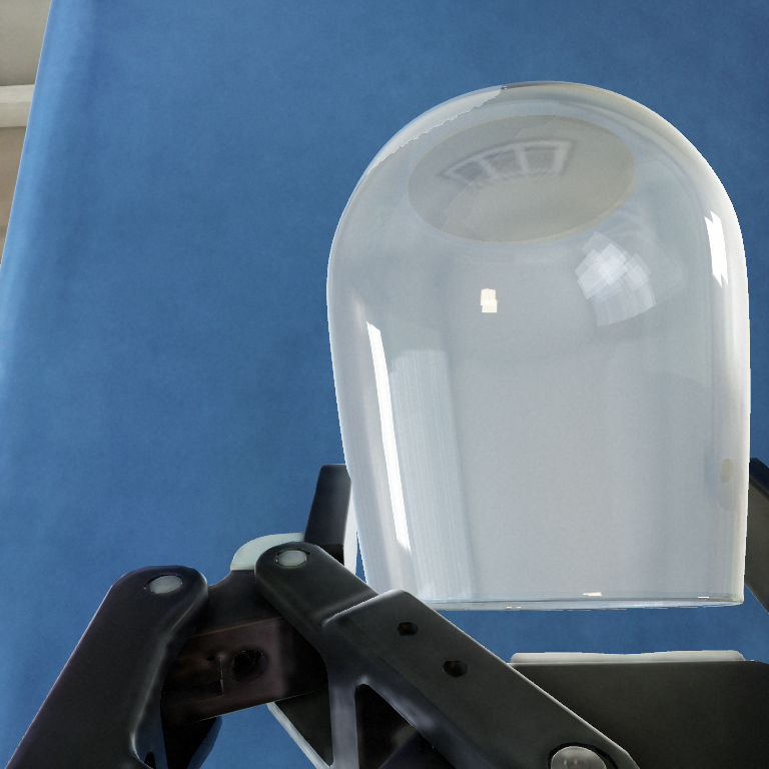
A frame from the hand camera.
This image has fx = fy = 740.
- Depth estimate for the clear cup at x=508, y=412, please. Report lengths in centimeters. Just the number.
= 12.0
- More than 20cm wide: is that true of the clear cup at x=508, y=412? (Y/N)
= N
